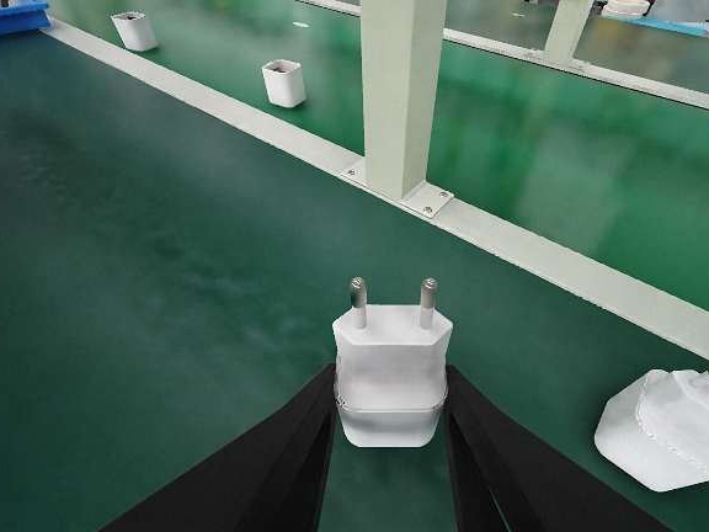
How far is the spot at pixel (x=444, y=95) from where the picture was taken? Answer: 447 mm
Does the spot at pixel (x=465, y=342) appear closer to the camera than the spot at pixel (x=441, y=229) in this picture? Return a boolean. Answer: True
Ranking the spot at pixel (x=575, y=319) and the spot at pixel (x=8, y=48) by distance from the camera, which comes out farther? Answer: The spot at pixel (x=8, y=48)
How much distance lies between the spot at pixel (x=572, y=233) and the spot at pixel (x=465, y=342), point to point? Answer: 153 mm
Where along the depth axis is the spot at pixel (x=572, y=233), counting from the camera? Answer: 263 mm
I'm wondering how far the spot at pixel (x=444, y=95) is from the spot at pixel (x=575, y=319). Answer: 362 mm
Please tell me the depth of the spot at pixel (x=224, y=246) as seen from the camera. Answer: 267 mm
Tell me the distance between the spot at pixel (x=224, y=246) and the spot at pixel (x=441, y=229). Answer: 165 mm
